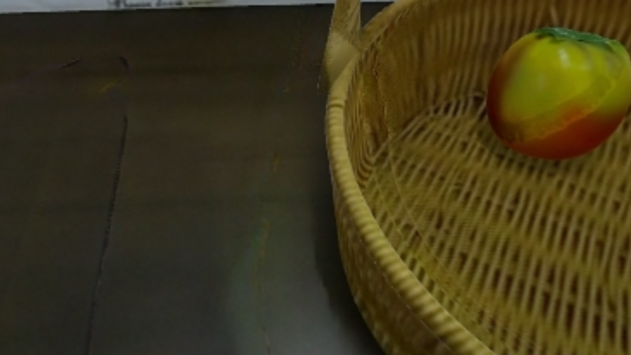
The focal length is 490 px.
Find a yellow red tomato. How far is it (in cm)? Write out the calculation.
Pixel: (547, 83)
Opposite edges: (547, 159), (571, 29)
Size in the image = sqrt((571 - 547)^2 + (159 - 29)^2) = 132 px
Actual size: about 7.0 cm
Depth = focal length * actual size / size in the image = 490 * 7.0 / 132 = 26.0 cm
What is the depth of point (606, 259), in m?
0.237
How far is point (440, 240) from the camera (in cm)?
24.6
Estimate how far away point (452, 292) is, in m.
0.229
